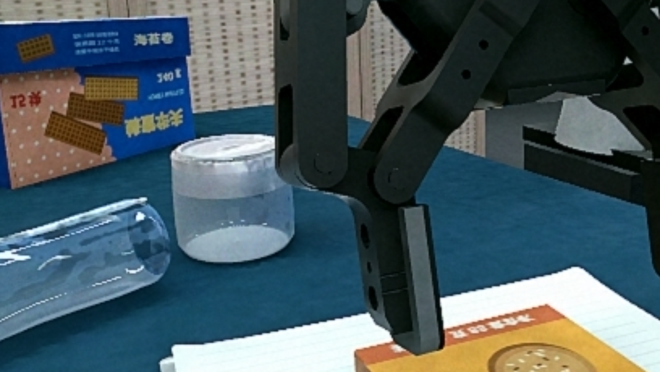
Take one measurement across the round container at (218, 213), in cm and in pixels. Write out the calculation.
True size ≈ 7.2 cm
Edges: (174, 214), (294, 212)
Size in the image = √((294 - 174)² + (214 - 212)²) = 120 px
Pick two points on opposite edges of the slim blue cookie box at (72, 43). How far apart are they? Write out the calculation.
True size ≈ 4.2 cm
Edges: (72, 19), (73, 67)
Size in the image = √((73 - 72)² + (67 - 19)²) = 48 px
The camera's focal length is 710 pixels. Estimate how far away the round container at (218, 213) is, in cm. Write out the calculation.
Depth = focal length × true size / size in the image = 710 × 7.2 / 120 = 42.6 cm
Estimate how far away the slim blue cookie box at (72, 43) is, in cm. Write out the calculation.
Depth = focal length × true size / size in the image = 710 × 4.2 / 48 = 62.1 cm
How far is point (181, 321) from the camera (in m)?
0.35
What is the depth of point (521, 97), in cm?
18.6
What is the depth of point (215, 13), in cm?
138.7
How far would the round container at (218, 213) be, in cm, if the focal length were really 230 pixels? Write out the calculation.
Depth = focal length × true size / size in the image = 230 × 7.2 / 120 = 13.8 cm
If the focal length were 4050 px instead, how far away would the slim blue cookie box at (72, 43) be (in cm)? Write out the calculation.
Depth = focal length × true size / size in the image = 4050 × 4.2 / 48 = 354.4 cm
